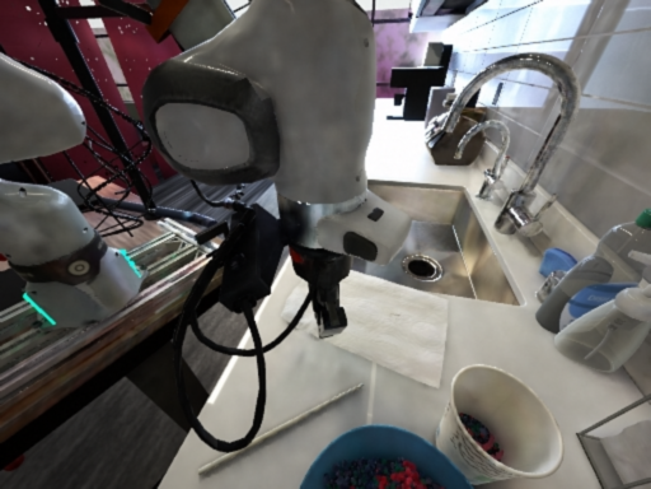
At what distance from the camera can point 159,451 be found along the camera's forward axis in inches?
38.47

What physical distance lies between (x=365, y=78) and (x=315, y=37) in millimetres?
39

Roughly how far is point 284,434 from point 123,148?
852 millimetres

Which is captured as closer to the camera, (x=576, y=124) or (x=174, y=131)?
(x=174, y=131)

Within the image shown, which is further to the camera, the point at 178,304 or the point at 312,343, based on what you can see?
the point at 178,304

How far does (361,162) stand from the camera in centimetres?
20.0

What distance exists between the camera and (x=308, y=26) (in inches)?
5.37

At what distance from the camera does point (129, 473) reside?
3.041 ft

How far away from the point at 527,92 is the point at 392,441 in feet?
3.335

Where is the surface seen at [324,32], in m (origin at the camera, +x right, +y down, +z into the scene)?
(0.000, -0.120, 0.138)

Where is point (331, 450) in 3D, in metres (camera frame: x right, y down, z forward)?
(0.006, 0.208, 0.246)

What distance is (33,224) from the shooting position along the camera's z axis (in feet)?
1.174

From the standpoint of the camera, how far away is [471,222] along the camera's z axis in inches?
31.37

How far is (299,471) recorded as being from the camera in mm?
278

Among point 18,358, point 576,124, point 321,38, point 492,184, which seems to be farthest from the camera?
point 492,184

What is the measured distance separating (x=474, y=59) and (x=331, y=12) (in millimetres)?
1688

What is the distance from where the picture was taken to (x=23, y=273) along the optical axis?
0.384m
